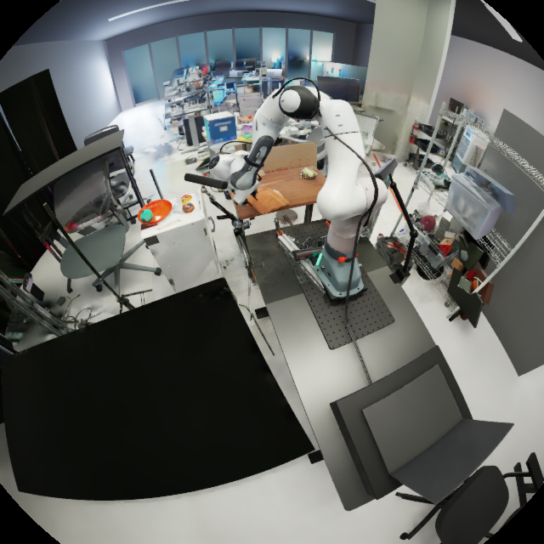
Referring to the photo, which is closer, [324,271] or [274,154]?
[324,271]

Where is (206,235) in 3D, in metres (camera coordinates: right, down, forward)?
(-0.316, -0.177, 1.099)

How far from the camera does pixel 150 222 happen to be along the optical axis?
1.017 m

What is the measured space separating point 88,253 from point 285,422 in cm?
168.8

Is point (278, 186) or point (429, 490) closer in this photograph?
point (429, 490)

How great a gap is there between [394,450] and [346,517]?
3.221 feet

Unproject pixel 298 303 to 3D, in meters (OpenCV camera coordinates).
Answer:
(0.104, 0.124, 0.913)

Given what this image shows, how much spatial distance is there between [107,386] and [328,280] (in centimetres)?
96.2

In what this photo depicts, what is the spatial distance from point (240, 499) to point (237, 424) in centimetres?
87.0

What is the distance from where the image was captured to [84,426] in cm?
57.1

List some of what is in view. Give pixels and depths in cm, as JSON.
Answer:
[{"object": "orange plate", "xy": [164, 210], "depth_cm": 106.7}, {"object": "laptop", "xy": [416, 456], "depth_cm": 46.7}]

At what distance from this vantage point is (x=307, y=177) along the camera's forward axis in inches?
52.34

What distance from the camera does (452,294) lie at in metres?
1.486

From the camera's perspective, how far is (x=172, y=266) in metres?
1.162

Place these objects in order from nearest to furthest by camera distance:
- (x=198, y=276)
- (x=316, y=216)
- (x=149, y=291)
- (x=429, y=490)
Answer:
(x=429, y=490) → (x=198, y=276) → (x=149, y=291) → (x=316, y=216)

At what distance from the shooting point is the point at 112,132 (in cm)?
176.7

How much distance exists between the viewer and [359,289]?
859 mm

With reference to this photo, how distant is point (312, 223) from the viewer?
1.181m
